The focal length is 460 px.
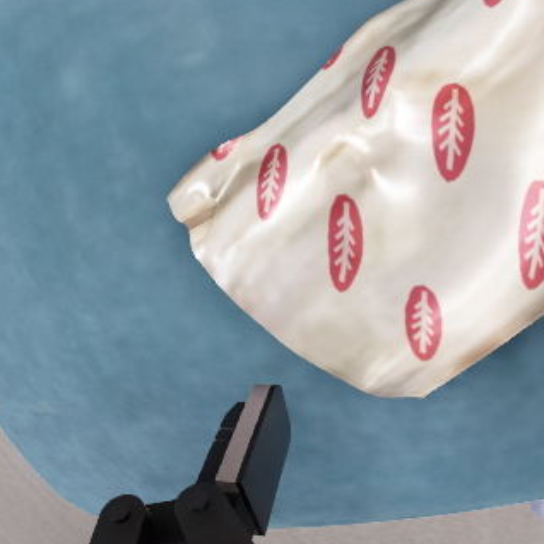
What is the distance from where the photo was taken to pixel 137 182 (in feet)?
0.478

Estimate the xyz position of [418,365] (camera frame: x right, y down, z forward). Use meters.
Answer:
(0.041, 0.027, 0.126)

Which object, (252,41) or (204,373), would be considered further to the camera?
(204,373)

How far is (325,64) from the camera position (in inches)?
4.69

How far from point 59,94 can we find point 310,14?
0.084m

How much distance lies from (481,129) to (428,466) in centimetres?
14.6

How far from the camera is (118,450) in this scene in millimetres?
208

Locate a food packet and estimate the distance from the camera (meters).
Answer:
(538, 69), 0.078 meters

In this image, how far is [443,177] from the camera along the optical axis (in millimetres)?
96

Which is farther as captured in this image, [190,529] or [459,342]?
[459,342]

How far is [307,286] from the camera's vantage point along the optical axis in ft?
0.388

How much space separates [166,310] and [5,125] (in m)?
0.091

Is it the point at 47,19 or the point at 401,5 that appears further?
the point at 47,19

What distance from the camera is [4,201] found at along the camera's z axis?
0.160 metres

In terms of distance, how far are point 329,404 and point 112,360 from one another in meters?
0.090

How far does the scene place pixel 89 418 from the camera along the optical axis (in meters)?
0.201

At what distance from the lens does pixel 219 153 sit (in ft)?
0.423

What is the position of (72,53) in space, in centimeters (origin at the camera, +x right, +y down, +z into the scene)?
(-6.8, -6.9, 13.2)
